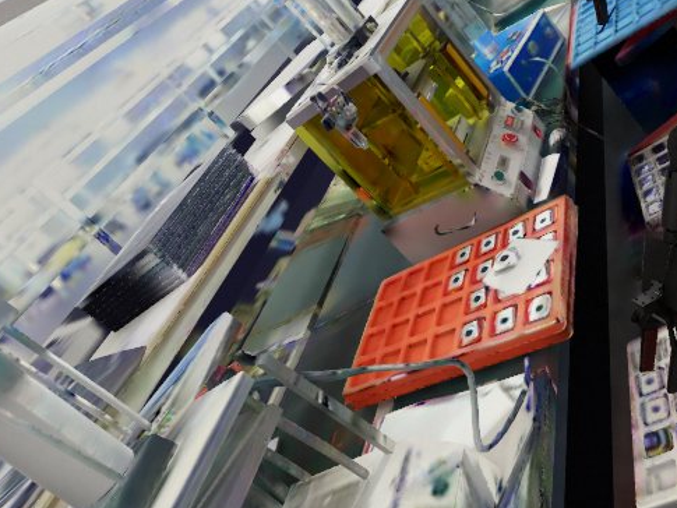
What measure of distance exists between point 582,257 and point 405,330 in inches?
44.56

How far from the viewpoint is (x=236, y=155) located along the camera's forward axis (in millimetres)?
1383

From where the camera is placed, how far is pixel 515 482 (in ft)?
2.967

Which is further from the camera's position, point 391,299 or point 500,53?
point 500,53

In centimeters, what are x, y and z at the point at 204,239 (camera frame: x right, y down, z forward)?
(-25.1, -3.0, 124.1)

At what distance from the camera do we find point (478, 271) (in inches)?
50.00

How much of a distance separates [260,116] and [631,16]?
1.079m

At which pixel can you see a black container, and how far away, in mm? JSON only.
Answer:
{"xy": [123, 286], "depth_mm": 1249}

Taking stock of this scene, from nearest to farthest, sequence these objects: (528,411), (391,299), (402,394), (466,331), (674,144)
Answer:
1. (674,144)
2. (528,411)
3. (466,331)
4. (402,394)
5. (391,299)

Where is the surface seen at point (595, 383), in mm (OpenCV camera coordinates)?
(776, 390, 1877)

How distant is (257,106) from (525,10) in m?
1.268

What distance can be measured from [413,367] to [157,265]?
0.523 m

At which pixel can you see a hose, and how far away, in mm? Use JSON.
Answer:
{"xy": [332, 376], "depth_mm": 897}

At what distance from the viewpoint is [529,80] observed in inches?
70.54

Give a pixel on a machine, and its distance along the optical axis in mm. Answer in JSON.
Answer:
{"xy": [439, 173], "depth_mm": 1392}

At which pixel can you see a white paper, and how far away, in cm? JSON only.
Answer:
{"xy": [512, 282], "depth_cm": 115.3}

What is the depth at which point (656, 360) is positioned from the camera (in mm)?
1138

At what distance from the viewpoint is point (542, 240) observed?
117.7 cm

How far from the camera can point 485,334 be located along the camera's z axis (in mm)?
1112

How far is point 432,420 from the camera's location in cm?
113.4

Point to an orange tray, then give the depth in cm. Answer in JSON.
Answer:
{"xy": [416, 320], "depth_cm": 132.3}

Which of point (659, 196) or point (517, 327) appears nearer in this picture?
point (517, 327)
